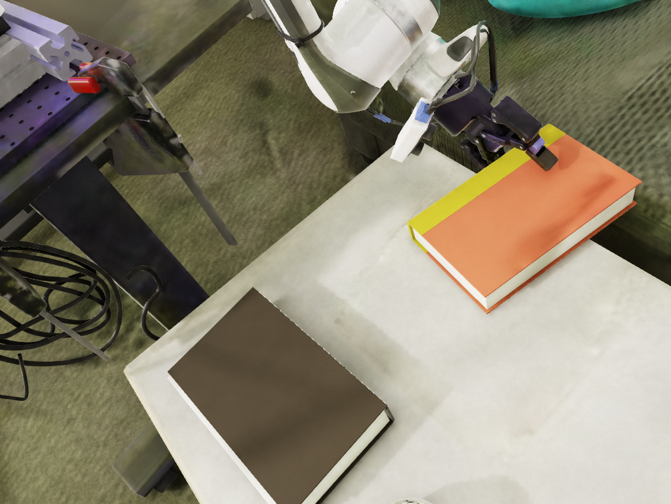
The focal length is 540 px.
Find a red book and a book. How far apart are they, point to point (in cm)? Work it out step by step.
Red book: pixel (489, 208), depth ≈ 68.9 cm
Book: pixel (251, 391), depth ≈ 62.4 cm
Difference across the image ≈ 36.4 cm
Depth difference = 68.9 − 62.4 = 6.5 cm
Distance = √(difference across the image² + depth difference²) = √(36.4² + 6.5²) = 37.0 cm
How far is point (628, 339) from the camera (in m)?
0.593
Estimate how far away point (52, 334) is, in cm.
71.9
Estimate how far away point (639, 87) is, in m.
0.820
